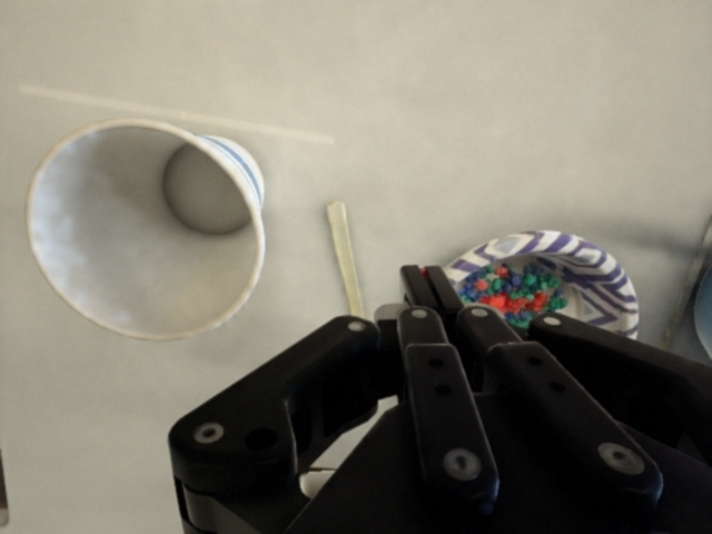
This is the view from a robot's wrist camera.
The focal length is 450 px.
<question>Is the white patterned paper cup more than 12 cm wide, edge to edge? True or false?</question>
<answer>false</answer>
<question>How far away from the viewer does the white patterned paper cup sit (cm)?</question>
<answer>23.6</answer>
